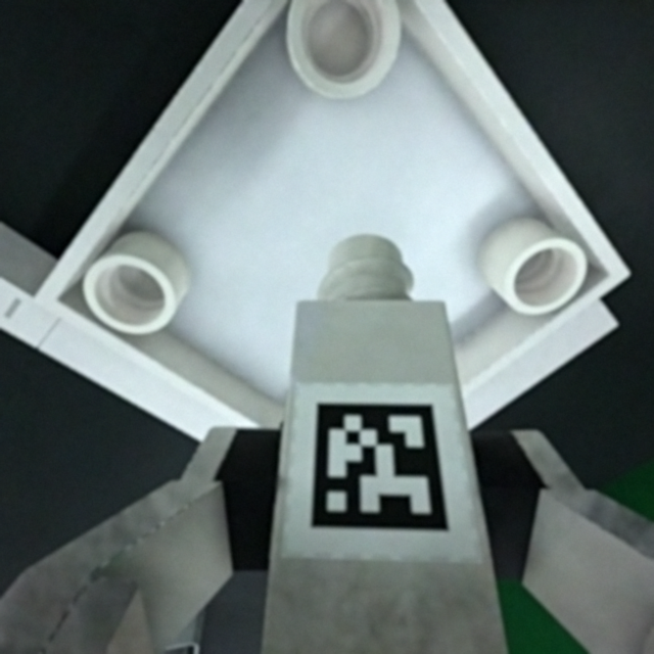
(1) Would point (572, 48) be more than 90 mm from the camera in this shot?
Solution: yes
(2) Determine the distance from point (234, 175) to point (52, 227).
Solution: 80 mm
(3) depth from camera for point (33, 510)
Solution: 254 mm
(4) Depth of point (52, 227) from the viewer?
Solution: 171 mm
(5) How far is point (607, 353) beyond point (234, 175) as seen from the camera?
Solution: 66 mm
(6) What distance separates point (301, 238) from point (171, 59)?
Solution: 77 mm
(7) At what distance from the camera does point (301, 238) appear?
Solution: 174 mm
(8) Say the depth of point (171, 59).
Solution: 146 mm
